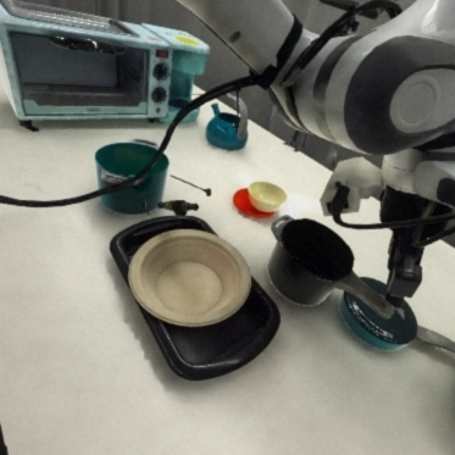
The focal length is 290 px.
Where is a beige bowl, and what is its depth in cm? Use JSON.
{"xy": [198, 273], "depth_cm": 41.9}
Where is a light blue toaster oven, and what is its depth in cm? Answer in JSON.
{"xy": [25, 57], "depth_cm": 51.7}
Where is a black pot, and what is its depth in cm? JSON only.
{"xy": [322, 266], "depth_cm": 48.4}
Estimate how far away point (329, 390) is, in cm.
34.1
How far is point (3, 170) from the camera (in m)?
0.485
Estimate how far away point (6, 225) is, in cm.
40.2
